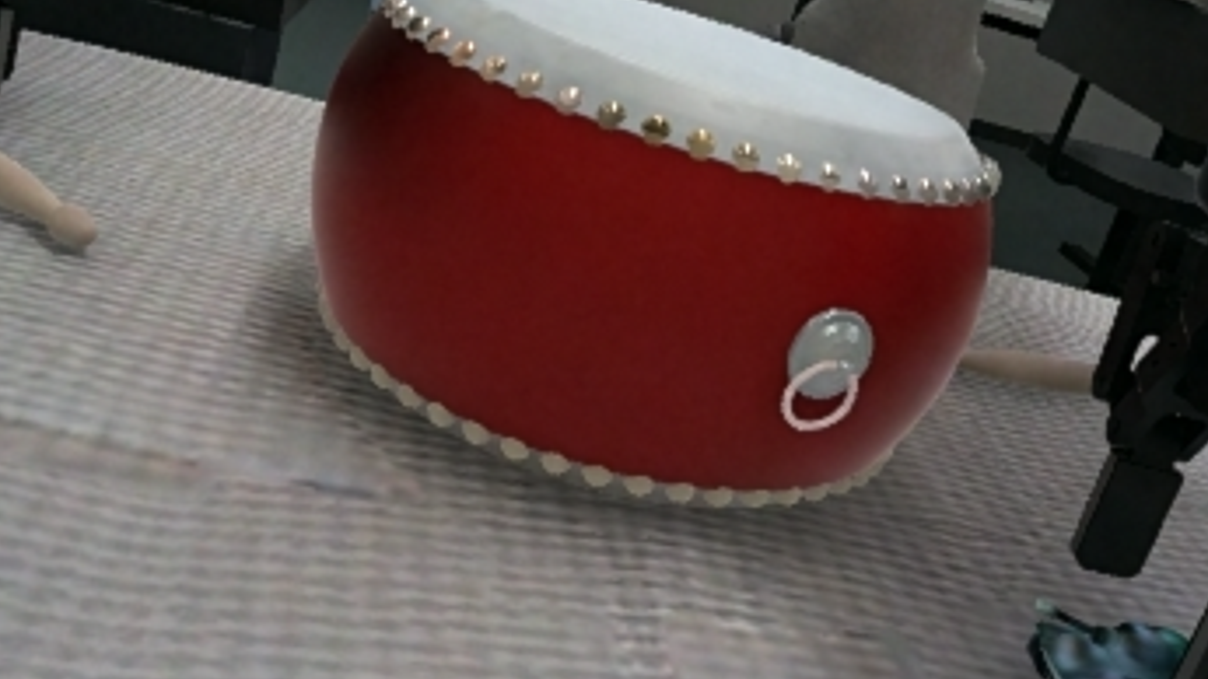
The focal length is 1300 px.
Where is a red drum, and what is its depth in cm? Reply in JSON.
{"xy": [712, 330], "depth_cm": 36.4}
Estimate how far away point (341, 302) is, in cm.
41.5
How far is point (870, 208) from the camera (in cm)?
37.7
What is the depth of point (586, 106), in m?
0.360
